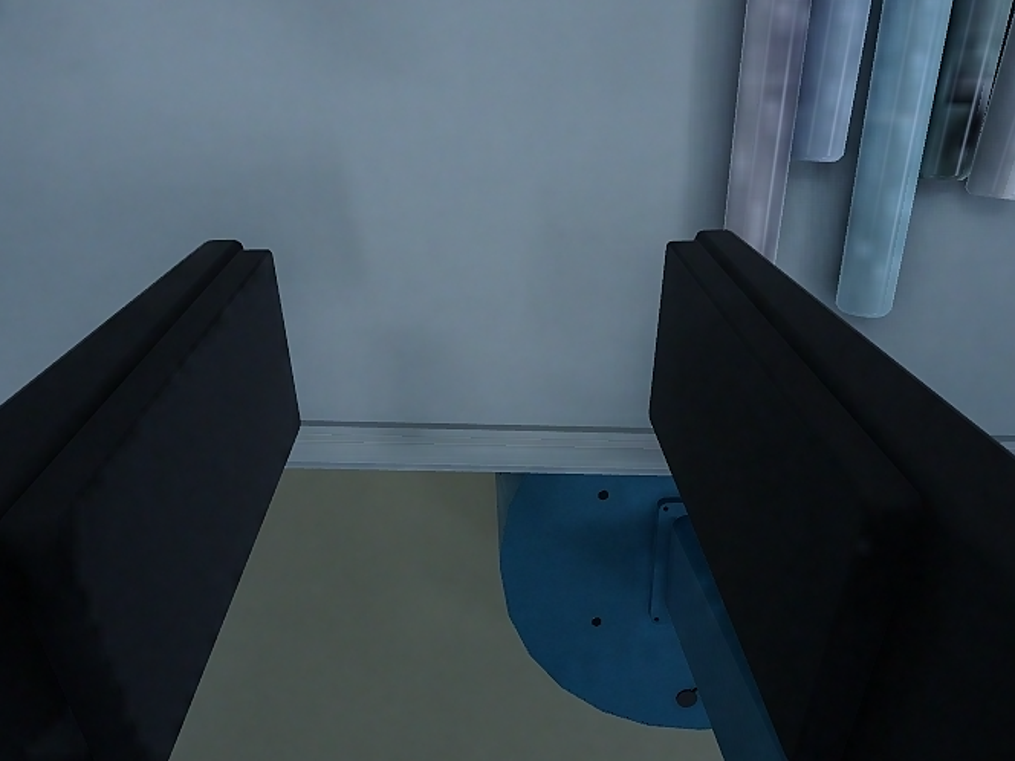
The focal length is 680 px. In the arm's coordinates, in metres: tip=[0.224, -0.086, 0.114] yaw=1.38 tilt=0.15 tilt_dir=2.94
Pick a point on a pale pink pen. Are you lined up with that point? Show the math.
Pale pink pen: pixel (766, 74)
Where the gripper would land: (474, 251)
Offset right in the image ~ 0.045 m
Offset up in the image ~ 0.028 m
Image right, in the arm's axes = (cos(yaw), sin(yaw)) = (cos(1.38), sin(1.38)) = (0.190, 0.982)
Image up, in the arm's axes = (-sin(yaw), cos(yaw)) = (-0.982, 0.190)
Move = offset right * image right + offset up * image up = 0.045 * (0.190, 0.982) + 0.028 * (-0.982, 0.190) = (-0.019, 0.050) m
Goal = tip + move = (0.224, -0.086) + (-0.019, 0.050) = (0.205, -0.036) m
Length of the move = sqrt((-0.019)**2 + 0.050**2) = 0.053 m
Lined up (within 0.02 m)? 0.053 >= 0.02, so no
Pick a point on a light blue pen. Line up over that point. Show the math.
Light blue pen: pixel (873, 257)
Where the gripper would land: (474, 251)
Offset right in the image ~ 0.066 m
Offset up in the image ~ 0.000 m
Image right, in the arm's axes = (cos(yaw), sin(yaw)) = (cos(1.38), sin(1.38)) = (0.190, 0.982)
Image up, in the arm's axes = (-sin(yaw), cos(yaw)) = (-0.982, 0.190)
Move = offset right * image right + offset up * image up = 0.066 * (0.190, 0.982) + 0.000 * (-0.982, 0.190) = (0.013, 0.065) m
Goal = tip + move = (0.224, -0.086) + (0.013, 0.065) = (0.237, -0.021) m
Length of the move = sqrt(0.013**2 + 0.065**2) = 0.066 m
Lined up to begin with (within 0.02 m)? 0.066 >= 0.02, so no
